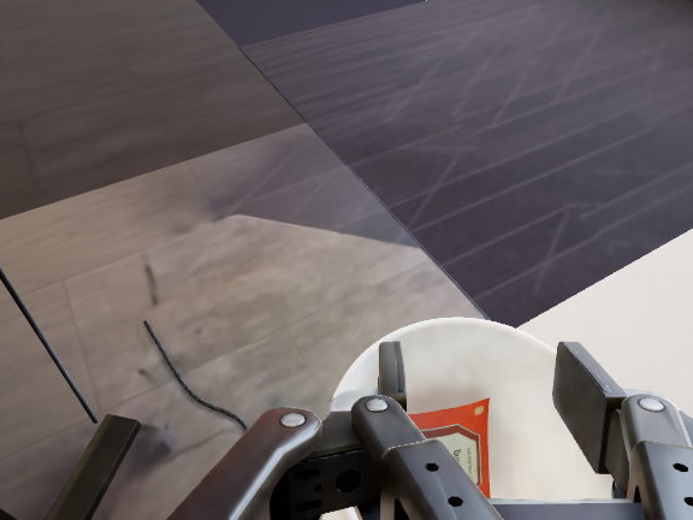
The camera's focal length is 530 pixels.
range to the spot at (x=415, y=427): 11.0 centimeters.
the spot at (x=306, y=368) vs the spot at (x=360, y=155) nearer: The spot at (x=306, y=368).
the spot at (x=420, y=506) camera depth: 8.2 centimeters.
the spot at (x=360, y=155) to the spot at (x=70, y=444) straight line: 121.1 centimeters.
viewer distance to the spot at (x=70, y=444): 119.3 centimeters.
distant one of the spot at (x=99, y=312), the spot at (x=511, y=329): The spot at (x=99, y=312).
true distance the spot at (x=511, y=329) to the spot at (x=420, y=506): 11.2 centimeters.
